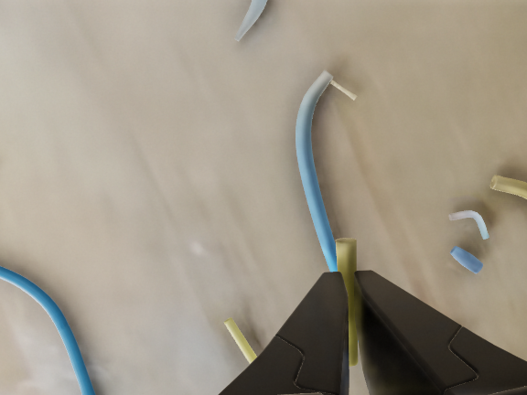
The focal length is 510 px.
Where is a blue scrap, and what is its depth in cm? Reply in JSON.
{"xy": [473, 266], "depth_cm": 16.1}
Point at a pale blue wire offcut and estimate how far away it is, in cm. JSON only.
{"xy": [255, 5], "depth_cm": 15.5}
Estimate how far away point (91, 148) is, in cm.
16.2
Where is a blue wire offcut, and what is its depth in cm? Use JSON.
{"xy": [321, 227], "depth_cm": 15.9}
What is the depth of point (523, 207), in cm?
16.5
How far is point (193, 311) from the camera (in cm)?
16.6
